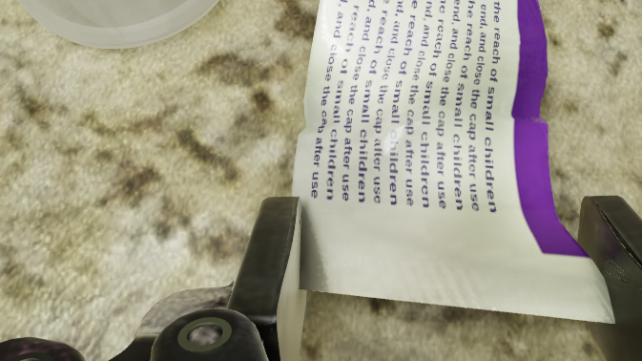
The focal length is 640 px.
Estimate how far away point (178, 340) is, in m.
0.073
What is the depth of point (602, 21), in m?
0.172
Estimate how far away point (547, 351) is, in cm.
13.7
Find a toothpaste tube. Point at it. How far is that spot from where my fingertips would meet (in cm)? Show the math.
Where the fingertips would meet: at (438, 232), depth ≈ 12.3 cm
Toothpaste tube: at (433, 107), depth ≈ 12.3 cm
Ahead = object depth − fingertip depth = 12.3 − 12.3 = 0.0 cm
Right of the fingertips ≈ -0.1 cm
Down from the fingertips ≈ -2.4 cm
Straight-line distance = √(ahead² + right² + down²) = √(0.0² + (-0.1)² + (-2.4)²) = 2.4 cm
